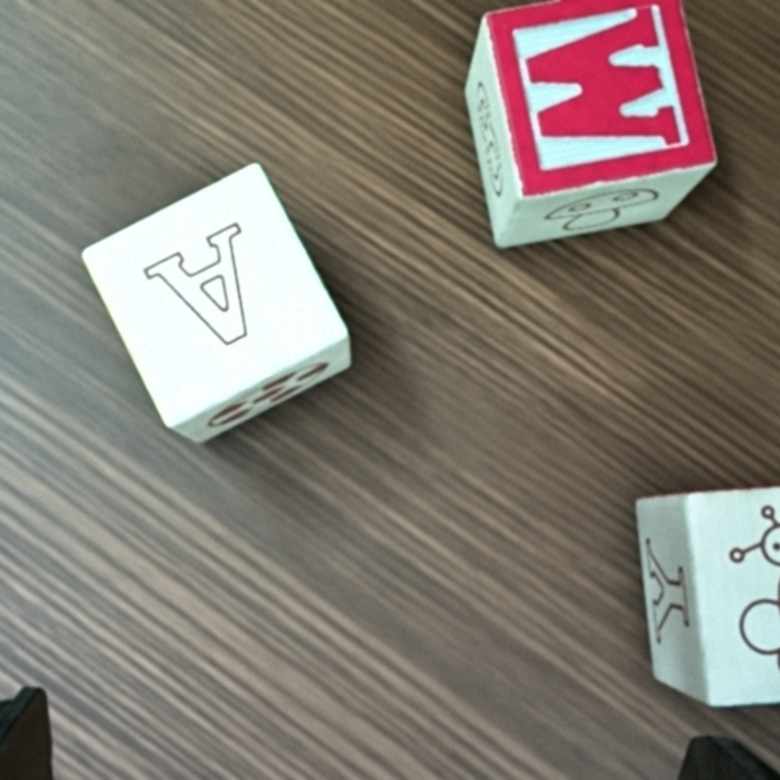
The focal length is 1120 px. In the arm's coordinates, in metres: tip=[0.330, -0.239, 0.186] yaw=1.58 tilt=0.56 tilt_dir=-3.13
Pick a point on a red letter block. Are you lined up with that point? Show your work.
Red letter block: at (577, 103)
Where the gripper would land: (360, 652)
Offset right in the picture ~ 0.028 m
Offset up in the picture ~ 0.087 m
Picture right, in the arm's axes = (cos(yaw), sin(yaw)) = (cos(1.58), sin(1.58)) = (-0.009, 1.000)
Picture up, in the arm's axes = (-sin(yaw), cos(yaw)) = (-1.000, -0.009)
Move = offset right * picture right + offset up * picture up = 0.028 * (-0.009, 1.000) + 0.087 * (-1.000, -0.009) = (-0.087, 0.027) m
New position = tip + move = (0.330, -0.239) + (-0.087, 0.027) = (0.243, -0.212) m
Distance to move = sqrt((-0.087)**2 + 0.027**2) = 0.091 m
Lined up (within 0.02 m)? 0.091 >= 0.02, so no
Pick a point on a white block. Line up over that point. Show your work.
White block: at (205, 316)
Where the gripper would land: (360, 652)
Offset right in the picture ~ -0.026 m
Offset up in the picture ~ 0.050 m
Picture right, in the arm's axes = (cos(yaw), sin(yaw)) = (cos(1.58), sin(1.58)) = (-0.009, 1.000)
Picture up, in the arm's axes = (-sin(yaw), cos(yaw)) = (-1.000, -0.009)
Move = offset right * picture right + offset up * picture up = -0.026 * (-0.009, 1.000) + 0.050 * (-1.000, -0.009) = (-0.050, -0.026) m
New position = tip + move = (0.330, -0.239) + (-0.050, -0.026) = (0.280, -0.265) m
Distance to move = sqrt((-0.050)**2 + (-0.026)**2) = 0.056 m
Lined up before moving (within 0.02 m)? 0.056 >= 0.02, so no
